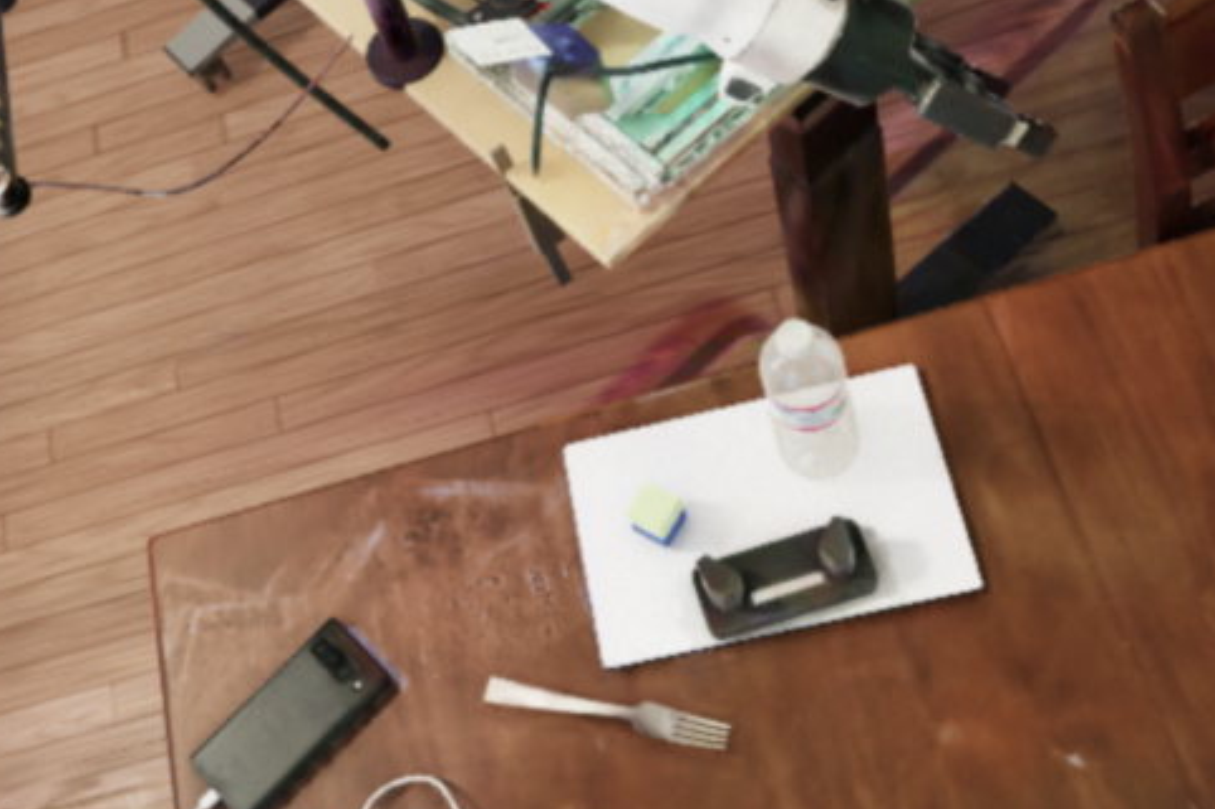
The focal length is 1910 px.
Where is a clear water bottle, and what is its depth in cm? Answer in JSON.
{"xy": [828, 427], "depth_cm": 146.0}
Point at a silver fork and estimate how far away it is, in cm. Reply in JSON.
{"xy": [507, 691], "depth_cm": 152.2}
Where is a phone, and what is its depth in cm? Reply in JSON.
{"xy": [258, 742], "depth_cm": 154.6}
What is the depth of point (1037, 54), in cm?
259.6
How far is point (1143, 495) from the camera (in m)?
1.470
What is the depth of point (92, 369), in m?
2.747
